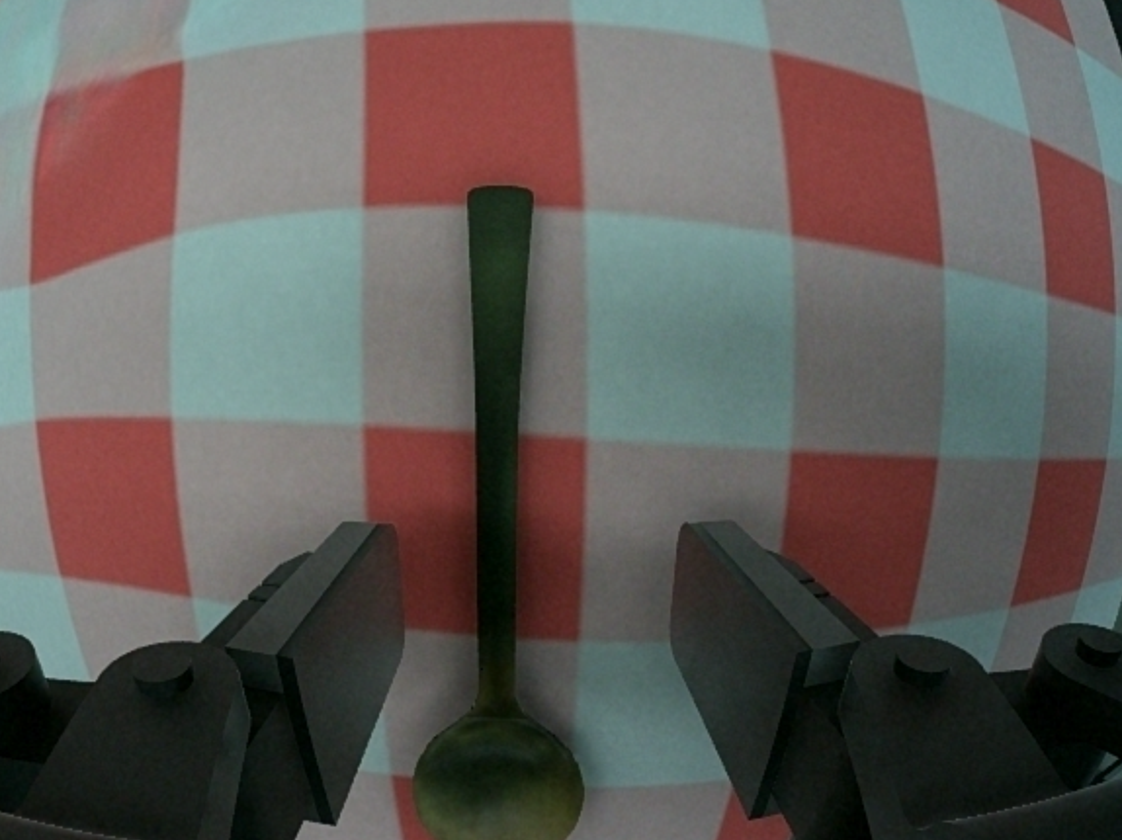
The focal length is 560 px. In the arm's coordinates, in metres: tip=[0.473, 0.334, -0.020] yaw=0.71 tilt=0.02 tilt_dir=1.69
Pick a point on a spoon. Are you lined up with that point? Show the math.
Spoon: pixel (515, 788)
Where the gripper would land: (534, 539)
Gap right in the picture ≈ -0.003 m
Gap up in the picture ≈ -0.059 m
Picture right, in the arm's axes = (cos(yaw), sin(yaw)) = (cos(0.71), sin(0.71)) = (0.758, 0.652)
Picture up, in the arm's axes = (-sin(yaw), cos(yaw)) = (-0.652, 0.758)
Move = gap right * picture right + gap up * picture up = -0.003 * (0.758, 0.652) + (-0.059) * (-0.652, 0.758) = (0.036, -0.047) m
Goal = tip + move = (0.473, 0.334) + (0.036, -0.047) = (0.509, 0.287) m
Length of the move = sqrt(0.036^2 + (-0.047)^2) = 0.059 m
Lined up (within 0.02 m)? 0.059 >= 0.02, so no
